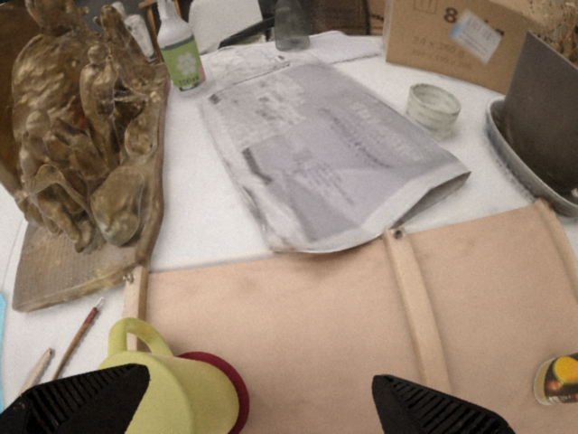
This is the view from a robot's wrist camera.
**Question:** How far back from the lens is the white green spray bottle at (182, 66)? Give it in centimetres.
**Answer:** roughly 38.5 cm

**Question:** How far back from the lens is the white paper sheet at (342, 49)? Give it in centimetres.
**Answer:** roughly 51.9 cm

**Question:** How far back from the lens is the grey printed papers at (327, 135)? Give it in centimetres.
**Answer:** roughly 33.1 cm

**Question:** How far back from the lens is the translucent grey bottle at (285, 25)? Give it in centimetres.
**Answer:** roughly 46.8 cm

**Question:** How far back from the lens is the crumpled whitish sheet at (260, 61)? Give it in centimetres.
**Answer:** roughly 47.3 cm

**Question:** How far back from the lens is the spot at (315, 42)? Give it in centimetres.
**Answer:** roughly 55.3 cm

